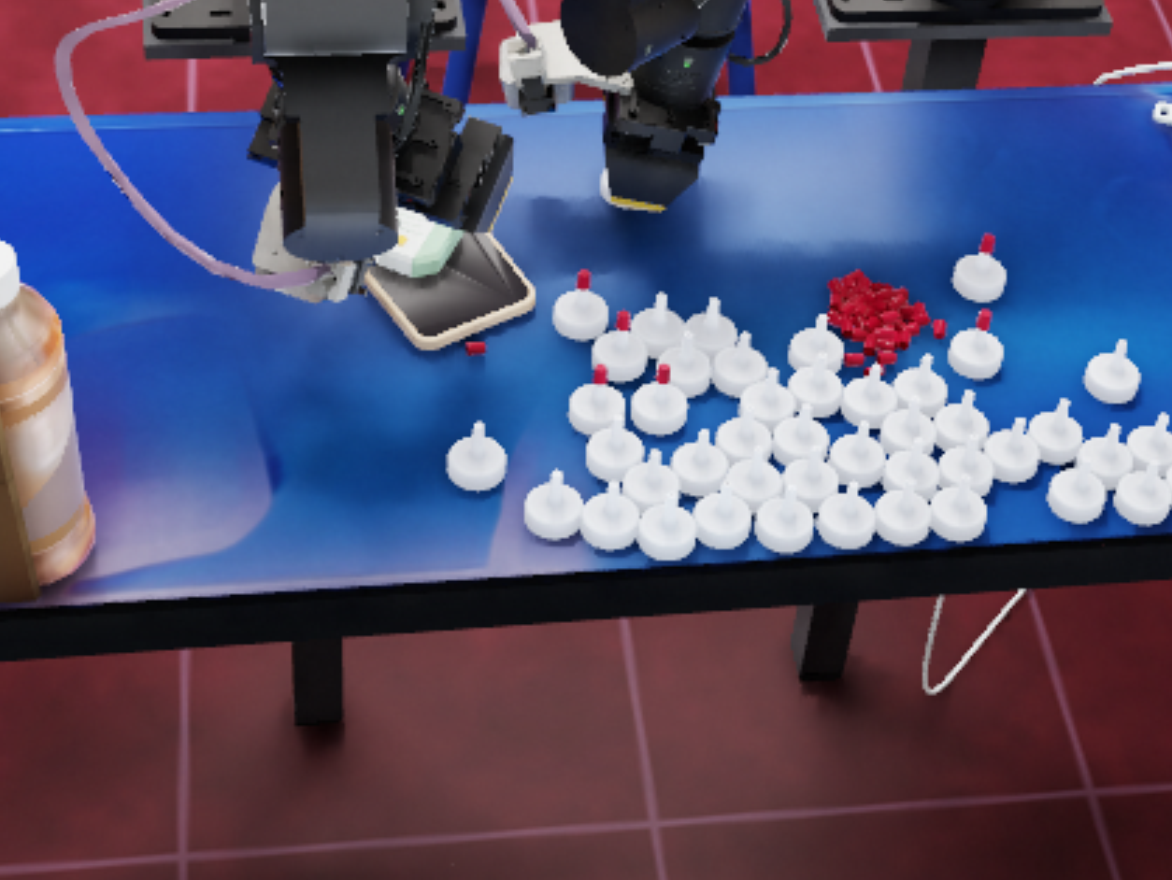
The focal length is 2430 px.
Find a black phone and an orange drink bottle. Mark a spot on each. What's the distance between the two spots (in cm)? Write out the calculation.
Black phone: at (421, 315), depth ≈ 142.8 cm
Orange drink bottle: at (60, 511), depth ≈ 123.2 cm
Difference in the image plane ≈ 18.2 cm
Depth difference = 142.8 - 123.2 = 19.6 cm
Distance = sqrt(difference in the image plane^2 + depth difference^2) = sqrt(18.2^2 + 19.6^2) = 26.7 cm
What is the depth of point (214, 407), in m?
1.370
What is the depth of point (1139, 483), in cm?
139.4
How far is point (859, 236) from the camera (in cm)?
154.4
